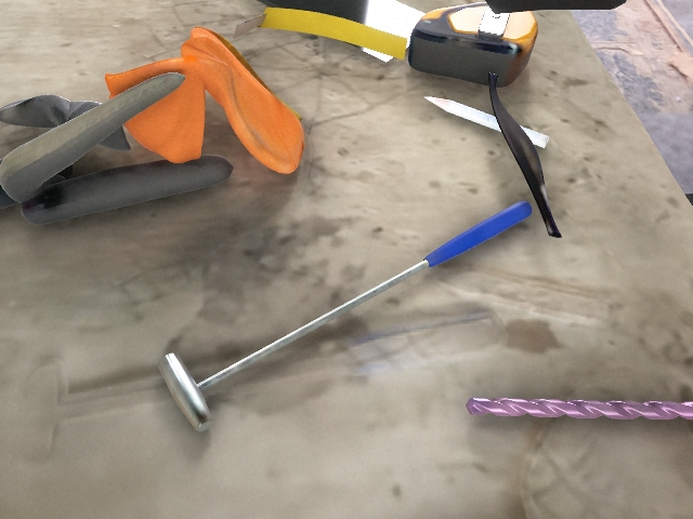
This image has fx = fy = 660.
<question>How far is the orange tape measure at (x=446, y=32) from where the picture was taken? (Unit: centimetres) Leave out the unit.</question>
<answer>43.2</answer>
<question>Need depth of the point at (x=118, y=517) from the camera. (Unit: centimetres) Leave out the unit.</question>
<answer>25.8</answer>
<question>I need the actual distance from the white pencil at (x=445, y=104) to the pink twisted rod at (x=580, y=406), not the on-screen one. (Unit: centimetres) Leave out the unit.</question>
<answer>21.7</answer>
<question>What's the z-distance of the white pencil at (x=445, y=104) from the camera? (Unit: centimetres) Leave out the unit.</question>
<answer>42.3</answer>
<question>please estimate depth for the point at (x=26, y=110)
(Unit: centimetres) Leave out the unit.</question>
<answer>37.5</answer>
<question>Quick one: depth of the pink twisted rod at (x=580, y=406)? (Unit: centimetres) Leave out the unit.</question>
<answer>28.6</answer>
